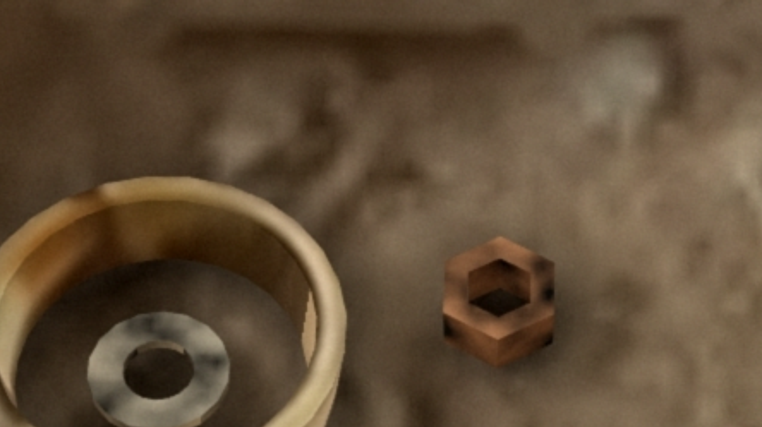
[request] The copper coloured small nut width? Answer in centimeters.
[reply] 1.3 cm
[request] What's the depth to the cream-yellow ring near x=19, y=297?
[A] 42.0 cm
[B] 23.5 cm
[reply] [A]
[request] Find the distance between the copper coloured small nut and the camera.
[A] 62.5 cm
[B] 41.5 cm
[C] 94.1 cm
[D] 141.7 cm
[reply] [B]
